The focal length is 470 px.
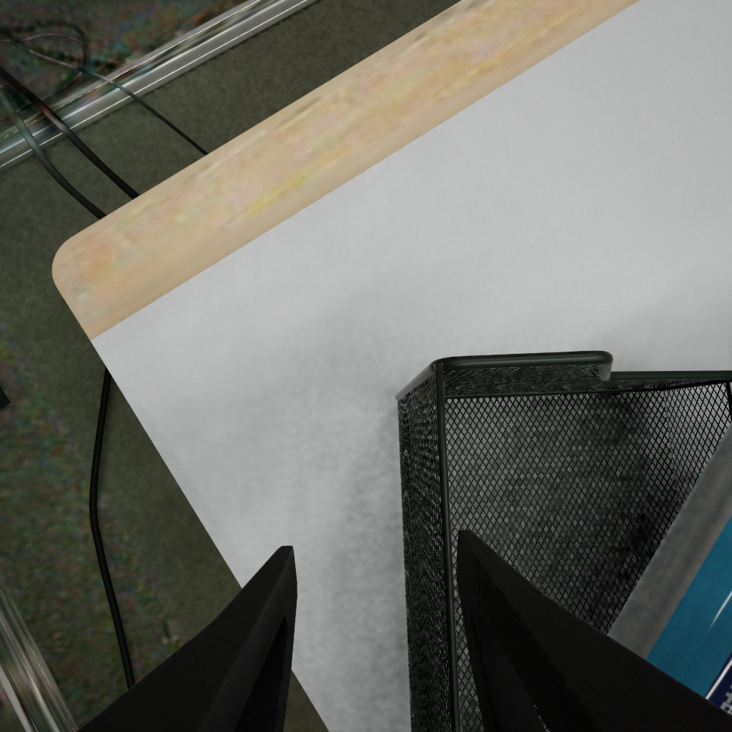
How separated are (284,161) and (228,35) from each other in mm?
849

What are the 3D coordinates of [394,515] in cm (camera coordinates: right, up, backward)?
(1.7, -9.0, -28.5)

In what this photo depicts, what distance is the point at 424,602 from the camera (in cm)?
18.7

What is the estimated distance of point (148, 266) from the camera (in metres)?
0.332

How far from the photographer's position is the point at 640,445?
0.282 metres

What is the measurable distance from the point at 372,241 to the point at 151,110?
909 millimetres

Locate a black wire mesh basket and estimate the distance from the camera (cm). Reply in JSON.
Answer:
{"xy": [595, 377], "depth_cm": 20.1}

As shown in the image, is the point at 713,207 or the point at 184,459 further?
the point at 713,207

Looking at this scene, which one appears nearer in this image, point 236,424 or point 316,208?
point 236,424

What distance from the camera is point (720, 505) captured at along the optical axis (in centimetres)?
19.8

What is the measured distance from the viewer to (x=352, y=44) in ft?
3.323

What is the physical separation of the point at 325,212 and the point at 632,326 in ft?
0.699

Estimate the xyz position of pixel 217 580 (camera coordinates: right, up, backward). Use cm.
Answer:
(-26.9, -38.9, -85.5)

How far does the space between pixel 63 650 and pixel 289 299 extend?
902 mm

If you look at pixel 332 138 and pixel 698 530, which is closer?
pixel 698 530

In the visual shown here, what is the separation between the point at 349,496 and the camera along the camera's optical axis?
287 millimetres

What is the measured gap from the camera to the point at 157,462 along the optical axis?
88.2cm

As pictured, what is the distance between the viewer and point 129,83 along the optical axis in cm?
94.2
